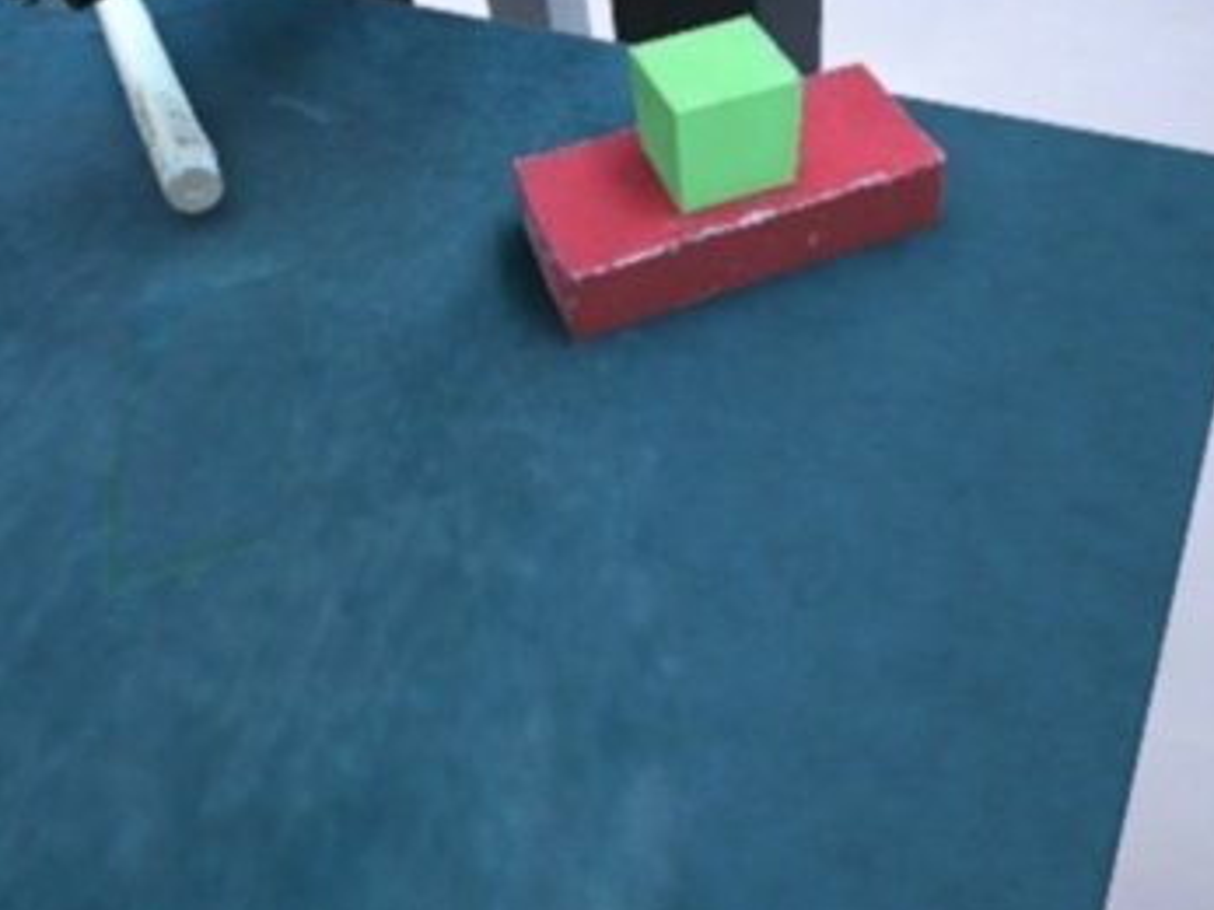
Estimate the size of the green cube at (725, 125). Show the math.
Actual size: about 9.7 cm
Edges: (699, 28), (745, 195)
Size in pixels = sqrt((745 - 699)^2 + (195 - 28)^2) = 173 px
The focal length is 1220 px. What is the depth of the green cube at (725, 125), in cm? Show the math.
Depth = focal length * actual size / size in pixels = 1220 * 9.7 / 173 = 68.4 cm
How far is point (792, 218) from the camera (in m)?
0.687
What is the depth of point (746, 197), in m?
0.691
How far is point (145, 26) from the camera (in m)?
0.950
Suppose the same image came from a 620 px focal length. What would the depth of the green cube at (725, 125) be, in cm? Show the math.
Depth = focal length * actual size / size in pixels = 620 * 9.7 / 173 = 34.8 cm
